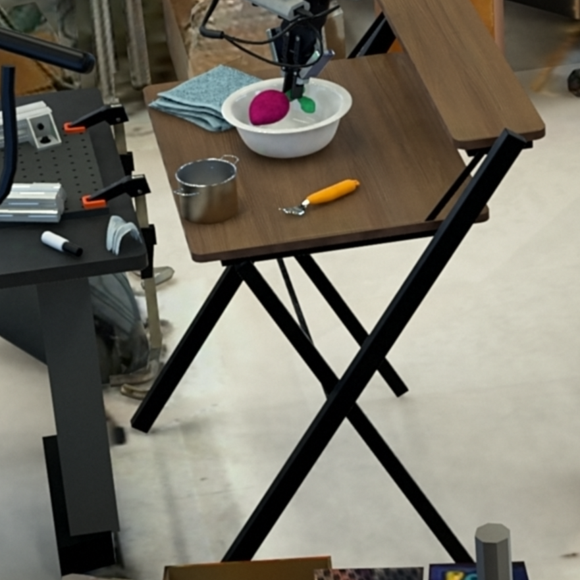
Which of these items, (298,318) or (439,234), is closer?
(439,234)

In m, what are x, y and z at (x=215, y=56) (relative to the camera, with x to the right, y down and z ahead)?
(-0.162, -0.508, 5.707)

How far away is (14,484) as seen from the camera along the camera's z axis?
4.62 m

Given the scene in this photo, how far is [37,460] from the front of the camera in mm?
4688

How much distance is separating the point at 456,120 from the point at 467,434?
35.58 inches

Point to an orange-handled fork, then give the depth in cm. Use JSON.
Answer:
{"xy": [349, 187], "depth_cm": 399.6}

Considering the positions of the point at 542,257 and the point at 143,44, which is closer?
the point at 542,257

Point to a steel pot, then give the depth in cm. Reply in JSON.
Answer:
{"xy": [218, 193], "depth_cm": 392.5}

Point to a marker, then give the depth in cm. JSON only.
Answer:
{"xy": [51, 237], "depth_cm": 384.8}

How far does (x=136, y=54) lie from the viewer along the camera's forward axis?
19.199 ft

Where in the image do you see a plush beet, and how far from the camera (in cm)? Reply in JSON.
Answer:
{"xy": [271, 106], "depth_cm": 411.6}

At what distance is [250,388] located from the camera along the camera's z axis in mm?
4853

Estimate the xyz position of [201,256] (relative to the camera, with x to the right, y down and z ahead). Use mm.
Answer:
(-131, -50, 3868)

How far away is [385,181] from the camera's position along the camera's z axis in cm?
403.3

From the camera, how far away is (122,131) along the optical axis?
13.730 ft

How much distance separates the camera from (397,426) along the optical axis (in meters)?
4.70

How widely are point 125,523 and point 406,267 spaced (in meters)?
1.00

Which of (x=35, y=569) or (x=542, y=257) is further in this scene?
(x=542, y=257)

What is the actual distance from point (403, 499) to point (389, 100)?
70.0 cm

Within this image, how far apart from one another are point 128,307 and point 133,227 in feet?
3.61

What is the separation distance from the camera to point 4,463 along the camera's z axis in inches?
184.49

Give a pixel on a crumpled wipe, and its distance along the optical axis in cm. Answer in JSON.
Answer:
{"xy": [112, 235], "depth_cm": 382.6}
